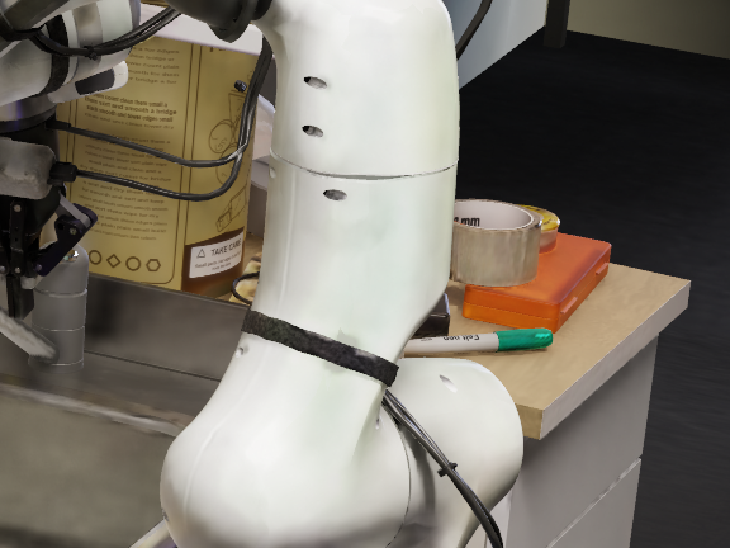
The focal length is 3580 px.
Prompt: I need to know: is the orange plastic case at pixel <532, 308> over 20 ft from the camera? Return a boolean.
Response: false

Prompt: Checking: how far is the surface at <207, 218> from my camera right now? (Unit: feet) Roughly is fine.
Response: approx. 10 ft

Prompt: Can you measure the surface at <396, 104> to the orange plastic case at pixel <532, 308>? (Unit: feet) Roughly is fine.
Response: approx. 3 ft

Prompt: I want to know how far the surface at <9, 287> is from the camera. (Unit: feet) Roughly is fine.
Response: approx. 9 ft

Prompt: So how far away from us is the surface at <515, 231> in this picture? (Unit: feet) Roughly is fine.
Response: approx. 10 ft

Prompt: Is the surface at <58, 481> at a shallower depth than the surface at <328, 350>? Return a boolean.
Response: false

Prompt: What depth does the camera see the surface at <140, 542> at? (Unit: feet) Roughly is fine.
Response: approx. 8 ft

